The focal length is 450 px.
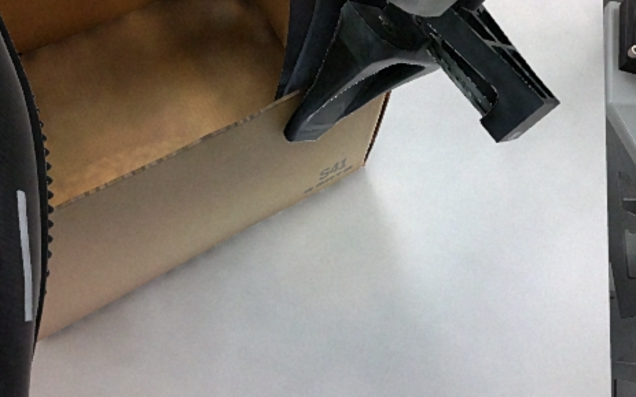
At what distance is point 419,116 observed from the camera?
1.135 feet

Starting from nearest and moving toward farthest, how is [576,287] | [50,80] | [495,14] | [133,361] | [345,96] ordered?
[345,96] → [133,361] → [576,287] → [50,80] → [495,14]

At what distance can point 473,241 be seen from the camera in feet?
1.009

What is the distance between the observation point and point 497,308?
0.950 feet

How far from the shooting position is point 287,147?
231mm

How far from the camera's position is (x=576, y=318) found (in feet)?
0.947

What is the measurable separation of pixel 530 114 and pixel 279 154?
12.7 centimetres

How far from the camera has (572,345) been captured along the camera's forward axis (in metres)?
0.282

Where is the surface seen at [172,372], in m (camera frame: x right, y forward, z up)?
(-0.086, 0.267, -0.104)

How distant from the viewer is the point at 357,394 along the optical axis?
0.871ft

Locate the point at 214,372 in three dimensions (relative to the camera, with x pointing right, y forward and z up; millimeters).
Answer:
(-61, 268, -104)

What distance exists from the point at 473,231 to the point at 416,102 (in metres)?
0.110

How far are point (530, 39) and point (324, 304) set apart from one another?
284 millimetres

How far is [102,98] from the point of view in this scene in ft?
1.100

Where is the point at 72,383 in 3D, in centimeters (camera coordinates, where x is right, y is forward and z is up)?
(-14.2, 26.3, -10.8)

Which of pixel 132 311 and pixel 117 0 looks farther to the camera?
pixel 117 0

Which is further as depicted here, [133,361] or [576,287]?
[576,287]

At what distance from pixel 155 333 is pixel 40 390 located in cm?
6.8

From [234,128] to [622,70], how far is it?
348mm

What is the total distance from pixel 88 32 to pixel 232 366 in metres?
0.272

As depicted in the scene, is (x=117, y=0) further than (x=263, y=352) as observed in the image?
Yes

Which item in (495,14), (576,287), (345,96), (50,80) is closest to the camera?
(345,96)

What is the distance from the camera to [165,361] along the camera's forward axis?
0.269 meters
